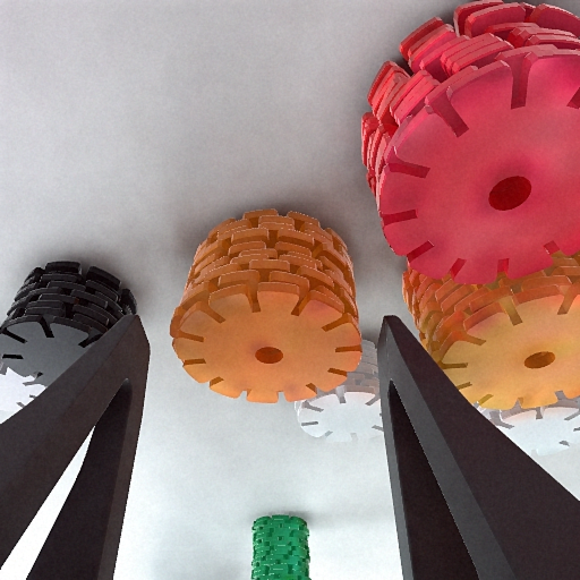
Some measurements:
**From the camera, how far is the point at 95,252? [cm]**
12.1

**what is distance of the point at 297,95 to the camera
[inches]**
3.6

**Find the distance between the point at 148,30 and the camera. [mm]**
83

